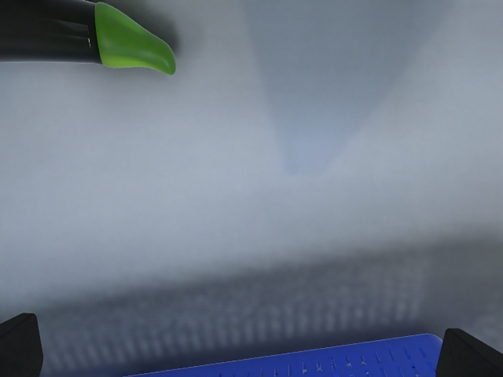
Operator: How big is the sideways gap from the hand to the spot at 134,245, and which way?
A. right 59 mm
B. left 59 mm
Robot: B
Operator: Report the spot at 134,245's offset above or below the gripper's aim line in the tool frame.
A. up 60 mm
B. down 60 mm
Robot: B
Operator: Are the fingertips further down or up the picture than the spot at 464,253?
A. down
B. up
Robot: A
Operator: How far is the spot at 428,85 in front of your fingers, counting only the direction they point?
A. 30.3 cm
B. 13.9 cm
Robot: B
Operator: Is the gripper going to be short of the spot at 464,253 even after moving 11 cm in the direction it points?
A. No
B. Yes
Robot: B
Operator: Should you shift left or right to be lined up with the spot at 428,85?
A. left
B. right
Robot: B
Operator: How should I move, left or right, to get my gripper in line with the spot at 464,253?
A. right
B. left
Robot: A
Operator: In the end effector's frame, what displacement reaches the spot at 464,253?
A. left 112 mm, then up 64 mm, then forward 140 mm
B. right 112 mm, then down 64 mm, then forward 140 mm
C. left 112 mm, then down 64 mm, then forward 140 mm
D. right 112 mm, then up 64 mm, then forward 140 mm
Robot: B
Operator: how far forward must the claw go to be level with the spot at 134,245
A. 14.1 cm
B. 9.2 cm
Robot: A
